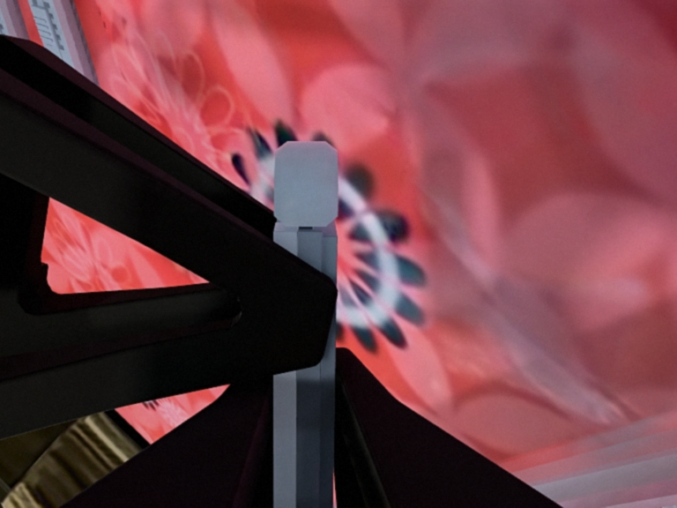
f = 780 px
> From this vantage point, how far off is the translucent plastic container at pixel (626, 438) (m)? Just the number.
0.221
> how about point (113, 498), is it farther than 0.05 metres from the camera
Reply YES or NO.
YES
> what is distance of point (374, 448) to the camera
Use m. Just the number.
0.100
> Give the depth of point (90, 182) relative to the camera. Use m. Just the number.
0.112
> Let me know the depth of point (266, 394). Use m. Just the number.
0.123
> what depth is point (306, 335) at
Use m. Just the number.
0.127
